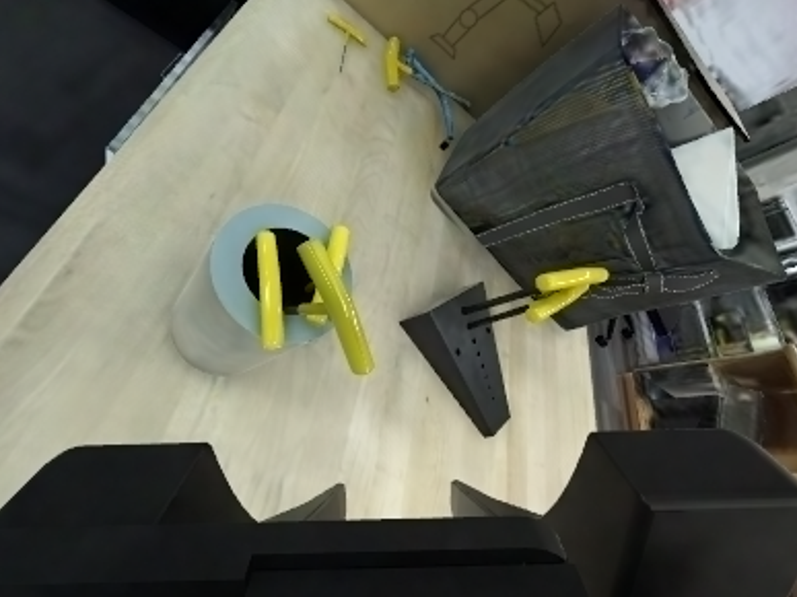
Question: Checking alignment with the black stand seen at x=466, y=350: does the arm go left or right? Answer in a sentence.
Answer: To reach the black stand seen at x=466, y=350, the hand has to go right.

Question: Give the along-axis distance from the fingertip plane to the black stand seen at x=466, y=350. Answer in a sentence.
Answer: The gripper's remaining advance to be level with the black stand seen at x=466, y=350 is 329 mm.

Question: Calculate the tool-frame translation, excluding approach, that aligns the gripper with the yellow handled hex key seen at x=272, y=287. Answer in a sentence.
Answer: To line the gripper up with the yellow handled hex key seen at x=272, y=287 in its own frame, it should move 74 mm left and 36 mm up.

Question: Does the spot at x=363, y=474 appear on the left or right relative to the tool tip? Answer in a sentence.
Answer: Compared with the jaws, the spot at x=363, y=474 is off to the left.

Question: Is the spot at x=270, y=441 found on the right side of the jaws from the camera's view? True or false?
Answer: false

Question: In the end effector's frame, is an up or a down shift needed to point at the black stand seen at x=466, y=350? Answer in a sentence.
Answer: For pointing at the black stand seen at x=466, y=350, the required vertical shift in gripper coordinates is down.

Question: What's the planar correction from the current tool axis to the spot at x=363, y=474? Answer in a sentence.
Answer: To line the gripper up with the spot at x=363, y=474 in its own frame, it should move 28 mm left and 216 mm down.

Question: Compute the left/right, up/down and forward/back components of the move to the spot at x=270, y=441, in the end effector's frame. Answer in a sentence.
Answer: The TCP reaches the spot at x=270, y=441 after a tool-frame translation of 113 mm left, 151 mm down and 175 mm forward.

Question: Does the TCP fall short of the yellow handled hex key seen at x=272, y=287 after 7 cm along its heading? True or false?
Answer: true

